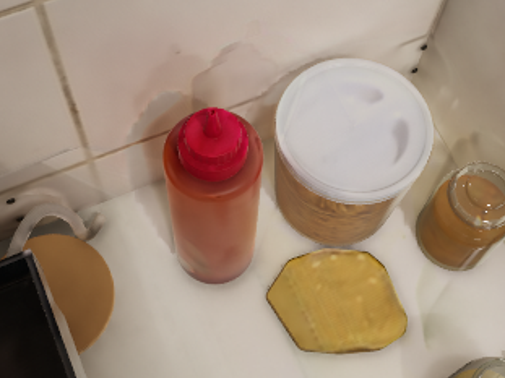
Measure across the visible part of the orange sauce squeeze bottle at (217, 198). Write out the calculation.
Actual span ≈ 7.6 cm
Opposite edges: (167, 198), (259, 198)
Span in pixels = 259 − 167 = 92 px
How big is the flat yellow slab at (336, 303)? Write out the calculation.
Actual span ≈ 11.8 cm
Opposite edges: (284, 327), (391, 279)
Span in pixels = √((391 − 284)² + (327 − 279)²) = 117 px
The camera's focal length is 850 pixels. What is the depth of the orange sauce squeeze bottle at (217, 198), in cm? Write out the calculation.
Distance = focal length × actual span ÷ span in pixels = 850 × 7.6 ÷ 92 = 70.2 cm
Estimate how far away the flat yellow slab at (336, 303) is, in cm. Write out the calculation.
Distance = focal length × actual span ÷ span in pixels = 850 × 11.8 ÷ 117 = 85.7 cm
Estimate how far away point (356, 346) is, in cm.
82.3
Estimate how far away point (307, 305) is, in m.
0.841
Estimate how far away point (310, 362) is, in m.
0.823
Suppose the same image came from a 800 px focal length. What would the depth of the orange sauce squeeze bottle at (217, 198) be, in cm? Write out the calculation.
Distance = focal length × actual span ÷ span in pixels = 800 × 7.6 ÷ 92 = 66.1 cm
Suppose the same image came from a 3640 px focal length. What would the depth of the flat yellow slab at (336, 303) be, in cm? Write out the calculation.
Distance = focal length × actual span ÷ span in pixels = 3640 × 11.8 ÷ 117 = 367.1 cm
